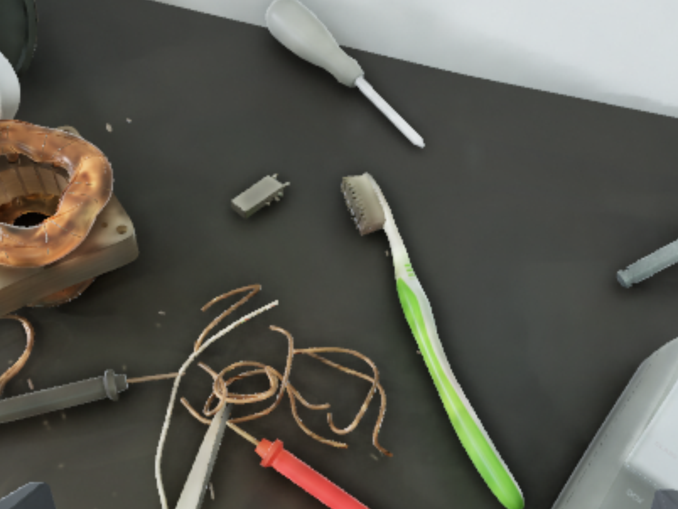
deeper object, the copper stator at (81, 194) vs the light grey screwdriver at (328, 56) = The light grey screwdriver.
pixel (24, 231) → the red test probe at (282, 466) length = 6 in.
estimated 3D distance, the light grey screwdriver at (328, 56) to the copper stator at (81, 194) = 7 in.
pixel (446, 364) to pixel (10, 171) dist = 9 in.
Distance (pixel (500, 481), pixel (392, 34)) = 12 in.
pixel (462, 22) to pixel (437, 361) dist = 10 in.
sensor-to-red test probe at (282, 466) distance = 11 in.
